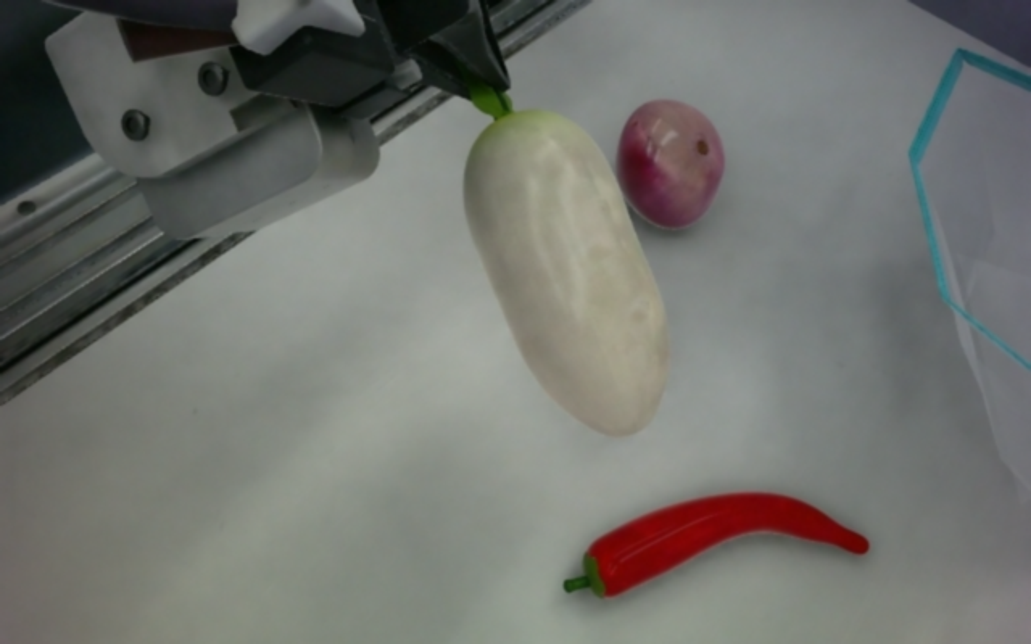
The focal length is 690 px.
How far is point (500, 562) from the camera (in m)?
0.371
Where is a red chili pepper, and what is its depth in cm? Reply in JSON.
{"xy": [653, 536], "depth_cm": 35.0}
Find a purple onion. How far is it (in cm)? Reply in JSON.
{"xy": [691, 168], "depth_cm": 44.4}
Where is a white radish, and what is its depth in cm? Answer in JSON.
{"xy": [535, 266], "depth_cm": 23.4}
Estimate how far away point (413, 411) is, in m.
0.408
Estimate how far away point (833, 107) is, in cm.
56.5
